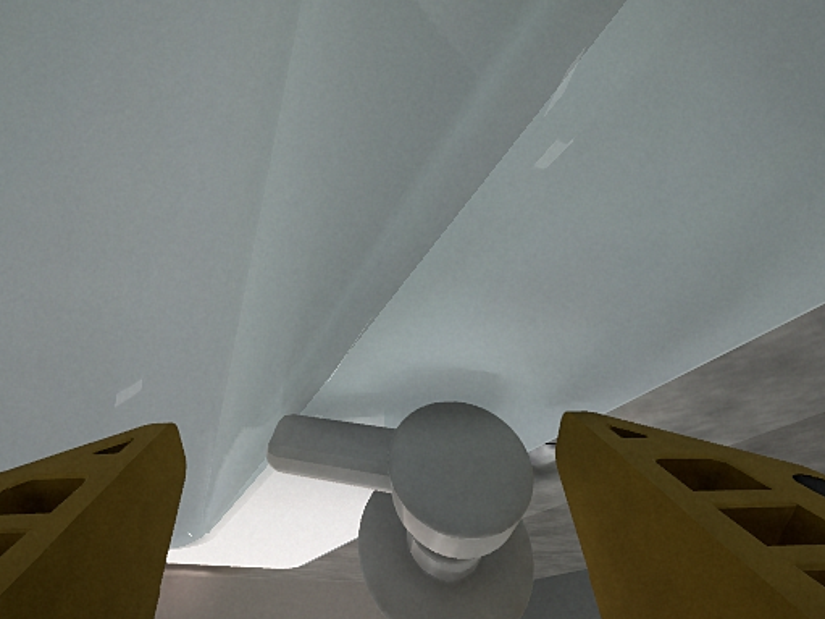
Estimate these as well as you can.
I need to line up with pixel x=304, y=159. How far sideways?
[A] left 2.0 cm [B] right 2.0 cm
[A] left 2.0 cm
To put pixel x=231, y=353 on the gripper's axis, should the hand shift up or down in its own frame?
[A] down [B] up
[A] down
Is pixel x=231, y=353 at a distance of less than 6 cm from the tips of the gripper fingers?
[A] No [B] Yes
[A] No
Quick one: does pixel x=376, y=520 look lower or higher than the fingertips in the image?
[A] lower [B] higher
[A] lower
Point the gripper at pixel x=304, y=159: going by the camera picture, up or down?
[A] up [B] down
[A] up
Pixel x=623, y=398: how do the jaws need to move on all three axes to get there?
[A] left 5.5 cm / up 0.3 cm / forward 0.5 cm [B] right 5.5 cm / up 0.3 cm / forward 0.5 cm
[B] right 5.5 cm / up 0.3 cm / forward 0.5 cm
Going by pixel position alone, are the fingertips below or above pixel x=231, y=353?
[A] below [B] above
[A] below
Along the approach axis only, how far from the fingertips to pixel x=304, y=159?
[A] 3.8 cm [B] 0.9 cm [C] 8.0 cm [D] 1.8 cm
[C] 8.0 cm
